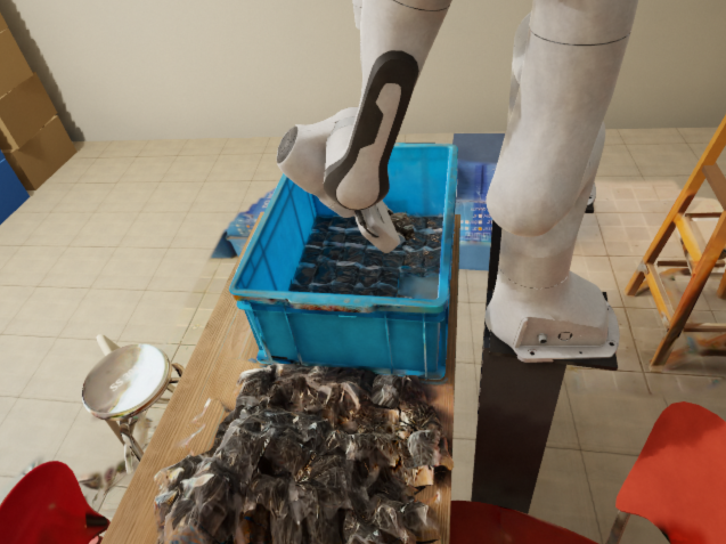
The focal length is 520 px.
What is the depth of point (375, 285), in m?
1.26
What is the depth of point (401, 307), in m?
0.93
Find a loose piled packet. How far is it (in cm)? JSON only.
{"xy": [227, 521], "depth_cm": 84.2}
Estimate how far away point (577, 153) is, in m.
0.63
